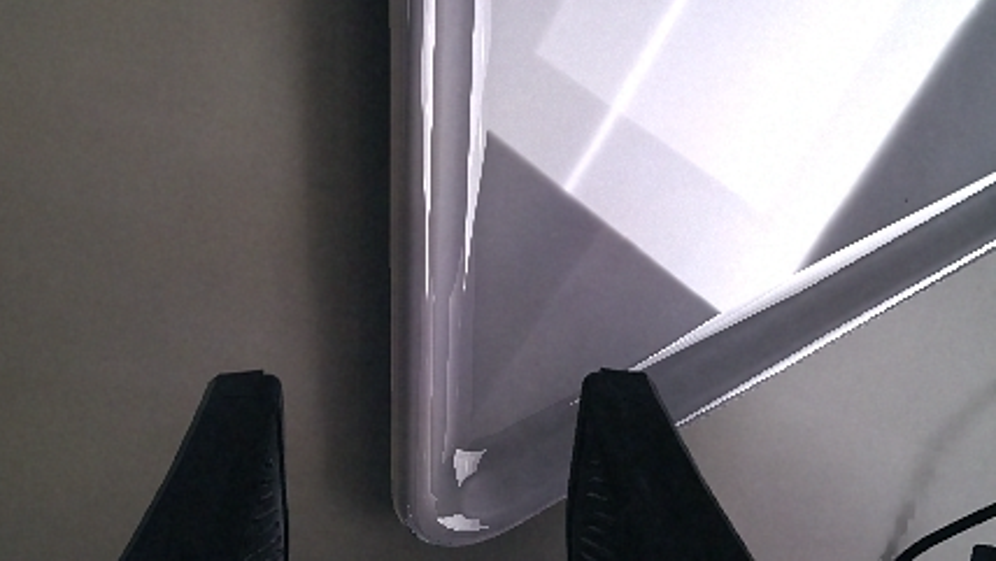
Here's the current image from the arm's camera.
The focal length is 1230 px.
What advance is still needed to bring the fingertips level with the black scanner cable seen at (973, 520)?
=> about 21.9 centimetres
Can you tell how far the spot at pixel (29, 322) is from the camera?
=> about 18.8 centimetres
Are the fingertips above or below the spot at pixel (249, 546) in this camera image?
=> above
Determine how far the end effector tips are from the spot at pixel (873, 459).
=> about 36.0 centimetres
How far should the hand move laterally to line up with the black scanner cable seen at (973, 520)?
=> right: 22.4 centimetres
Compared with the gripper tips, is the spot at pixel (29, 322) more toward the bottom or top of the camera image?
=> top
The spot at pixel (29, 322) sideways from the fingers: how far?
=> left: 6.0 centimetres
